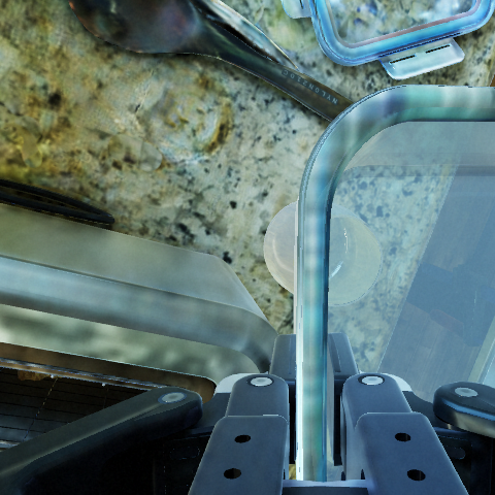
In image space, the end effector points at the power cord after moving up.
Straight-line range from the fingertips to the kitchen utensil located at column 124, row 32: 33 cm.
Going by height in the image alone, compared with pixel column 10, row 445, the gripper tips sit higher.
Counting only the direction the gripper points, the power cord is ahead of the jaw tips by 22 cm.
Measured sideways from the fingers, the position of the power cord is 17 cm left.
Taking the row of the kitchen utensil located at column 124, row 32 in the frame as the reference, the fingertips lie below it.
